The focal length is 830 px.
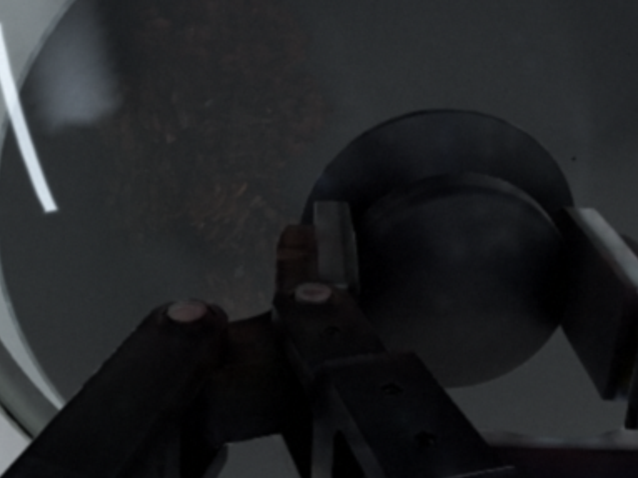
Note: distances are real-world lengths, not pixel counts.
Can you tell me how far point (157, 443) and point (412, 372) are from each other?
32mm

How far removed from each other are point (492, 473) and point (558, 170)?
10.4 centimetres

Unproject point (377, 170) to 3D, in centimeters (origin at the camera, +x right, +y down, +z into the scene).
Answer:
(1.2, -1.4, 16.6)

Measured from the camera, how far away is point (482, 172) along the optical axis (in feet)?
0.542

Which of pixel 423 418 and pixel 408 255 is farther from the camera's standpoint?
pixel 408 255

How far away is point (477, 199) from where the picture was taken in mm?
149

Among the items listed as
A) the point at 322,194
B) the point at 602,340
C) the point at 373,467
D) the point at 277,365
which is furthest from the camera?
the point at 322,194

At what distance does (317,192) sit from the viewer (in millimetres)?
171

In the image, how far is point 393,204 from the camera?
152mm

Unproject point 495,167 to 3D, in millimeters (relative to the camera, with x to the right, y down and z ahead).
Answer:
(36, -14, 166)

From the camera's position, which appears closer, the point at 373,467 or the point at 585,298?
the point at 373,467

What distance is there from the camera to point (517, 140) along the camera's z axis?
16.7 centimetres

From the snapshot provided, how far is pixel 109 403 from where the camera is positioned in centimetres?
10.0

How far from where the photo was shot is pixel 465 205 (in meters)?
0.148

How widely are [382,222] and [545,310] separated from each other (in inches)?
1.42

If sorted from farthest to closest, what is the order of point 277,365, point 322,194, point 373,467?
point 322,194 → point 277,365 → point 373,467

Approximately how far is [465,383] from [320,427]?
0.224 feet

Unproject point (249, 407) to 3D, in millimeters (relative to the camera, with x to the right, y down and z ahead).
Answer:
(-10, 24, 120)

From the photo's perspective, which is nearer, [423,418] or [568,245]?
[423,418]

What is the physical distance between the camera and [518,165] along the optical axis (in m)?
0.167

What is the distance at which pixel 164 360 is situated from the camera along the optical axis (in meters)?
0.108

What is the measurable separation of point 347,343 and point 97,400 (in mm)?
33

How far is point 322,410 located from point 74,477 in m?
0.030
